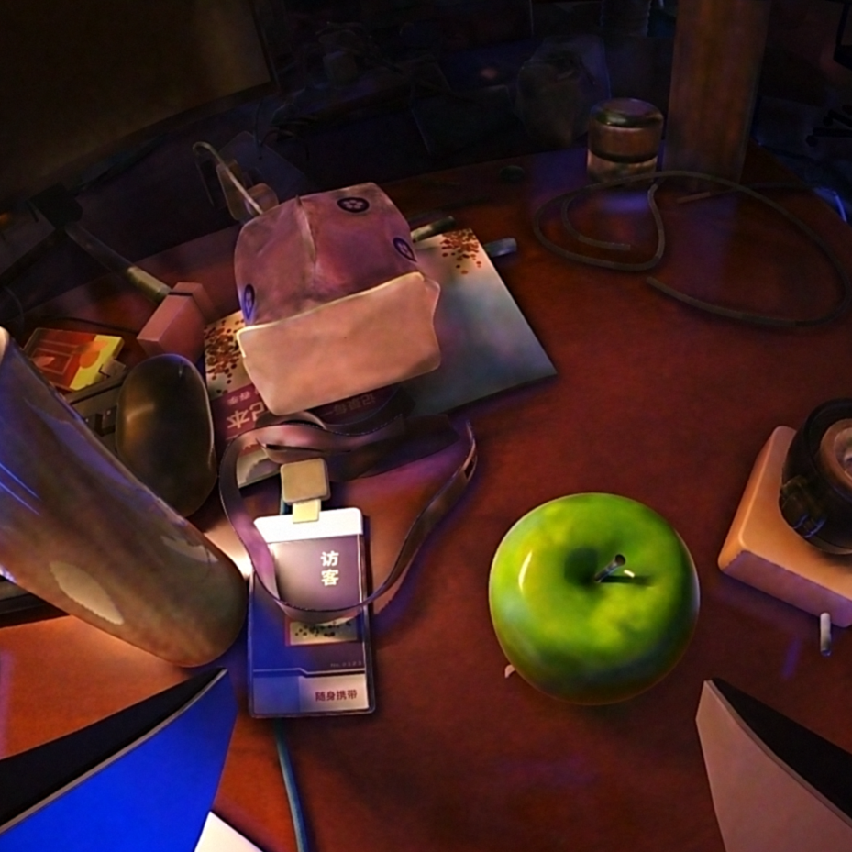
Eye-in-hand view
gripper to the short cylinder @ (x=619, y=124) move?? left right up down fwd back
Answer in a sentence.
It needs 0.096 m right, 0.222 m up and 0.353 m forward.
right of the claw: pixel (x=324, y=243)? Yes or no?
No.
how far left or right do the fingers have to go to be in line with the id badge @ (x=302, y=666)
Answer in a sentence.
It's 0.085 m left.
